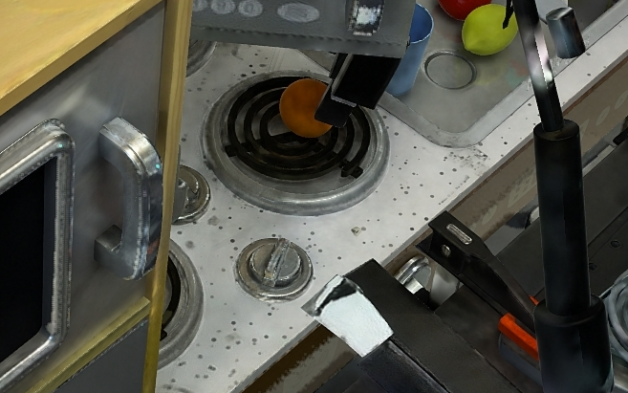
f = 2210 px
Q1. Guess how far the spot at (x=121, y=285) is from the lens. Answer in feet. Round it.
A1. 4

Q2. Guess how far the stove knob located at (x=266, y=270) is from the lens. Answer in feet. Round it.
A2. 5

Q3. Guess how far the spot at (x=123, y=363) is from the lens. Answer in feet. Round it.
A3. 4

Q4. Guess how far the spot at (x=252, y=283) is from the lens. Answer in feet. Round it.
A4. 5

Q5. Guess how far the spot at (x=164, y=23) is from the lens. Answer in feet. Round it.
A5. 4

